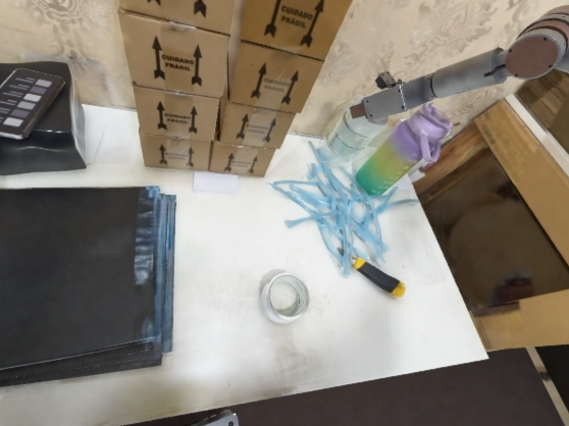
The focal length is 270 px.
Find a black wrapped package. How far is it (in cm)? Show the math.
Pixel: (61, 138)
Edge pixels: (19, 63), (21, 174)
Apparent size = √((21 − 19)² + (174 − 63)²) = 111 px
Real size ≈ 22.4 cm
Distance = focal length × real size / apparent size = 270 × 22.4 / 111 = 54.5 cm
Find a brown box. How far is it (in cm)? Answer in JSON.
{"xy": [147, 55], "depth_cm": 41.4}
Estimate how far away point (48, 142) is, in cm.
50.1
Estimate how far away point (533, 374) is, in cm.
146.4
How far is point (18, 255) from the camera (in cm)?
46.5
